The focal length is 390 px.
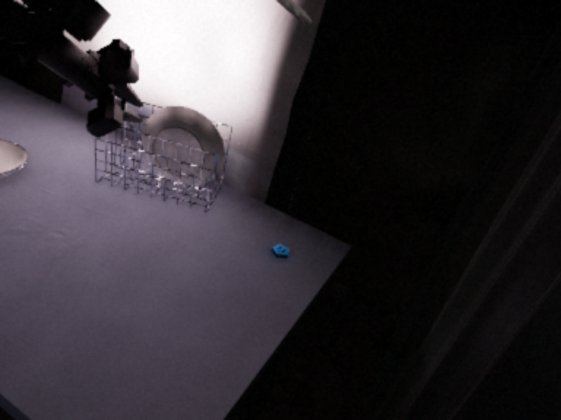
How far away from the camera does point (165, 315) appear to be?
557 mm

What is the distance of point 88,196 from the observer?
768mm

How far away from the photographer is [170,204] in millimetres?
812

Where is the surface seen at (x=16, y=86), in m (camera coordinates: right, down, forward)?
(-0.786, -0.367, 1.169)

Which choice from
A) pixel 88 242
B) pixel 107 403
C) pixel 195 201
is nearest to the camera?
pixel 107 403

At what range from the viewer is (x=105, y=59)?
66.3 cm

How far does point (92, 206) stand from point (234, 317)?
1.210ft

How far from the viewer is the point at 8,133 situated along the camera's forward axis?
90.9 cm

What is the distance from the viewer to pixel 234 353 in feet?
1.732

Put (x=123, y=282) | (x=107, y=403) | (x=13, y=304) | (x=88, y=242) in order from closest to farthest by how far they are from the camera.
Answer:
(x=107, y=403), (x=13, y=304), (x=123, y=282), (x=88, y=242)

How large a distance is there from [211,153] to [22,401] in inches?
19.99

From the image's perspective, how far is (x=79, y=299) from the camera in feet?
1.792

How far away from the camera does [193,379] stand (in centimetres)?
48.0

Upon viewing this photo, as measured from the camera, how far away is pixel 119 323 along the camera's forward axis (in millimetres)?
528

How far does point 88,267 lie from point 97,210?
16.5 centimetres

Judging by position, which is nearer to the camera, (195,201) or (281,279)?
(281,279)

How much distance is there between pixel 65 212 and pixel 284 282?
41.5cm

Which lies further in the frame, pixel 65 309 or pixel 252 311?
pixel 252 311

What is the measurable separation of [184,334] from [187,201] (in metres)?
0.363

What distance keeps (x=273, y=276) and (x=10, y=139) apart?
0.689 meters

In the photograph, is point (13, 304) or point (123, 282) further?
point (123, 282)

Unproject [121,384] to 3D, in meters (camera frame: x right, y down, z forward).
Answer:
(-0.186, 0.204, 0.455)

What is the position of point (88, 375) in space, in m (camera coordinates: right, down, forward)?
(-0.224, 0.193, 0.455)
